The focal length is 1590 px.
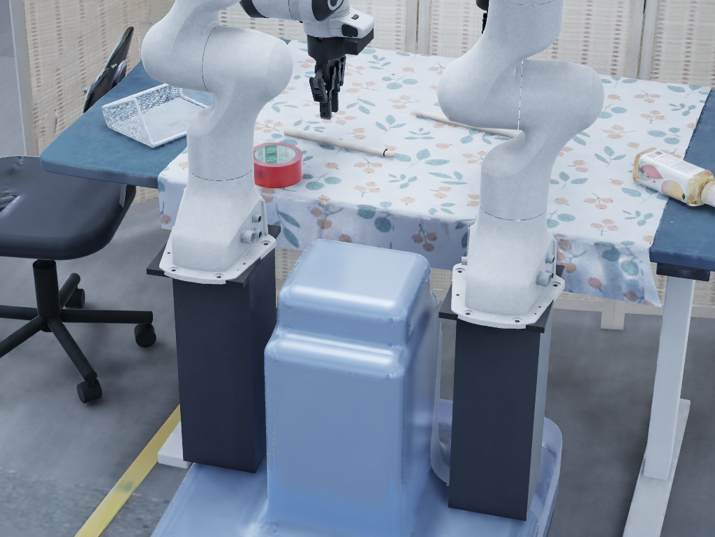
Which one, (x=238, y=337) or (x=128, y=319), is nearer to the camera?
(x=238, y=337)

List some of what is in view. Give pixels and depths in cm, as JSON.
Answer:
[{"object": "office chair", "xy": [38, 211], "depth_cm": 351.8}, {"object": "white wire mesh tray", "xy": [177, 110], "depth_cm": 321.4}, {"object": "drink bottle", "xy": [689, 191], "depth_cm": 285.1}, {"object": "wooden stick", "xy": [296, 135], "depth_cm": 309.8}, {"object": "red tape roll", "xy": [281, 156], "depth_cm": 298.6}]

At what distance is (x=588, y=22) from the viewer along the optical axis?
3.52 metres

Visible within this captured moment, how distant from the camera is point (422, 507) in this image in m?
2.78

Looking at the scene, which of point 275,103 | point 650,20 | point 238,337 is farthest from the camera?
point 650,20

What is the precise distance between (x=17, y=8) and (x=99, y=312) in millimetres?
772

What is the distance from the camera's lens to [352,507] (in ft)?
8.70

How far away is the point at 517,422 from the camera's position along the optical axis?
105.76 inches

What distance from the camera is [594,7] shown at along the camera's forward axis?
3.50 m

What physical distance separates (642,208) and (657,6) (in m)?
0.80

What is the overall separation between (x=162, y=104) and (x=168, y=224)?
0.35m

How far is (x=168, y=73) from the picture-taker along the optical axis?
2.56 meters

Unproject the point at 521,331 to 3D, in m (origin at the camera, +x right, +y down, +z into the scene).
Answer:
(0.268, 0.103, 2.597)

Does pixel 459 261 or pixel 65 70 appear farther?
pixel 65 70

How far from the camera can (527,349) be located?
2.61 m

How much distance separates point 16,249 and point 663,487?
1467mm

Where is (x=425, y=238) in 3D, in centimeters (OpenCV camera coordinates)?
(12.2, -5.3, 285.5)

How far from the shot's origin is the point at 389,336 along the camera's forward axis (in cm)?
252.4
